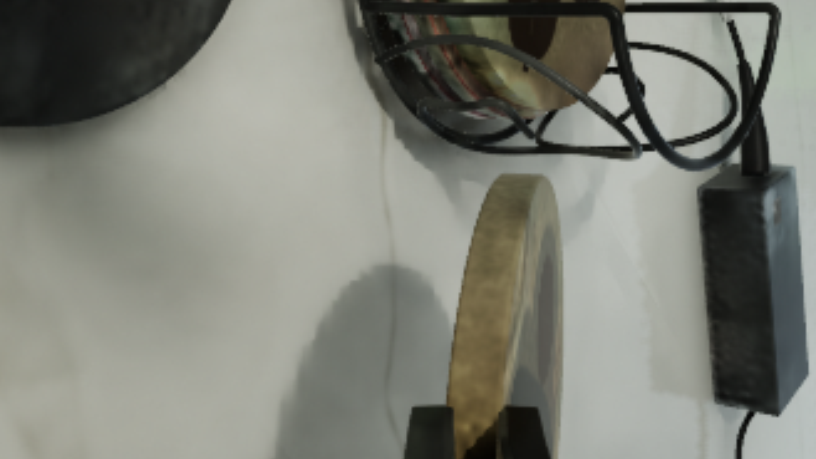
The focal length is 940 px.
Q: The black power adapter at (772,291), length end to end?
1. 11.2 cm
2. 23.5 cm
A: 1
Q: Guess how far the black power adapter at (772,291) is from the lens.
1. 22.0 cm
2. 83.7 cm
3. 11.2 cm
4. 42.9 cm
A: 4
